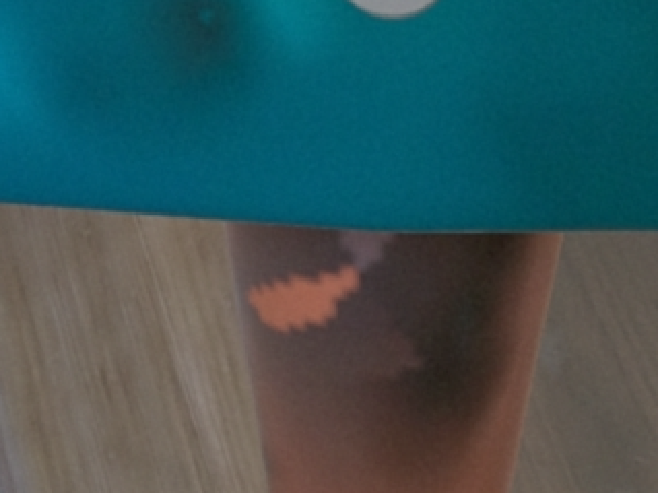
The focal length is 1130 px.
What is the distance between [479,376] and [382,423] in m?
0.018

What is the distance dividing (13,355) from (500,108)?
0.538 m

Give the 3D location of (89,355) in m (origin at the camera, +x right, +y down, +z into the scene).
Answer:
(-0.121, 0.056, 0.596)

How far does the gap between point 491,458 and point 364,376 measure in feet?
0.107

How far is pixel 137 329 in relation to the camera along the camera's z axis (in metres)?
0.570

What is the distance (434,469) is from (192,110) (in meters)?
0.075

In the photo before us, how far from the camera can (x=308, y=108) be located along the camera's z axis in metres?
0.151

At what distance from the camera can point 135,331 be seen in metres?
0.571

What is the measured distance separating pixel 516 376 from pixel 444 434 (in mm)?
17

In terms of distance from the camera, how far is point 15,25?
15.0 cm

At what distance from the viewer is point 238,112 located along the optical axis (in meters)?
0.153

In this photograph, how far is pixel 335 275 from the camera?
0.174 meters

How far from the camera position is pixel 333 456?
0.623 ft

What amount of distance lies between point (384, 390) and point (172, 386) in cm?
37.9

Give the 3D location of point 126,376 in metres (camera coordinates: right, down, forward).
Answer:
(-0.099, 0.065, 0.573)

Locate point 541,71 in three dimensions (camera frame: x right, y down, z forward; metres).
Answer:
(0.028, -0.023, 0.146)

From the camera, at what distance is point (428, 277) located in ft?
0.564

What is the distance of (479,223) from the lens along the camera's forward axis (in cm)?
15.8
